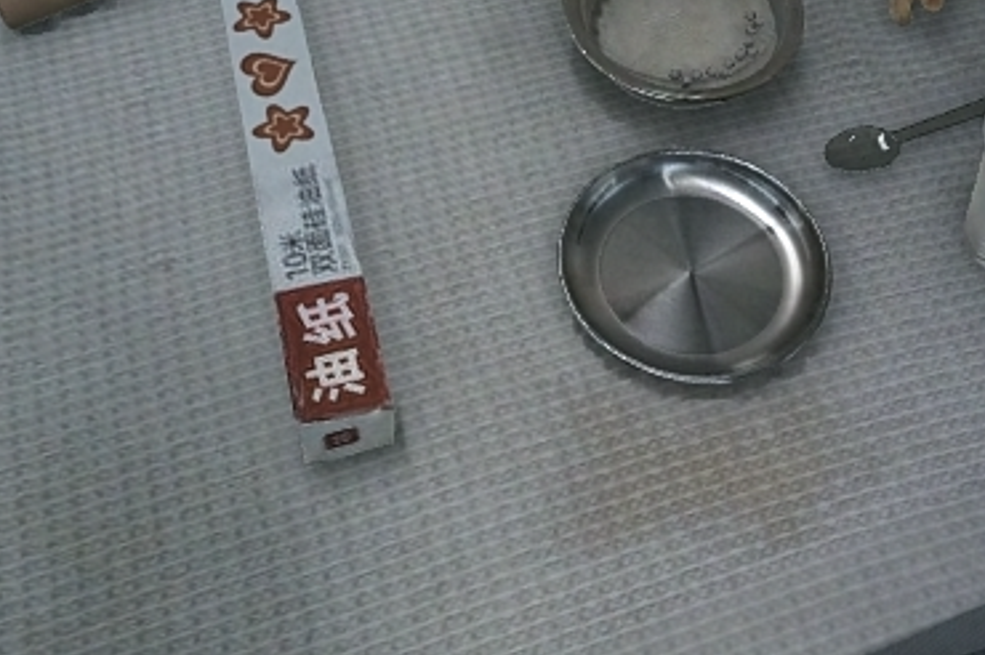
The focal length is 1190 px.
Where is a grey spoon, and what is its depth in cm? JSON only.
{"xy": [839, 155], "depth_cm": 66.3}
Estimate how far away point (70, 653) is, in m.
0.510
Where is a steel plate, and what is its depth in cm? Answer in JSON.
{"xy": [637, 264], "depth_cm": 62.4}
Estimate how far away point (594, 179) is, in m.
0.636
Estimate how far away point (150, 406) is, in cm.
57.4
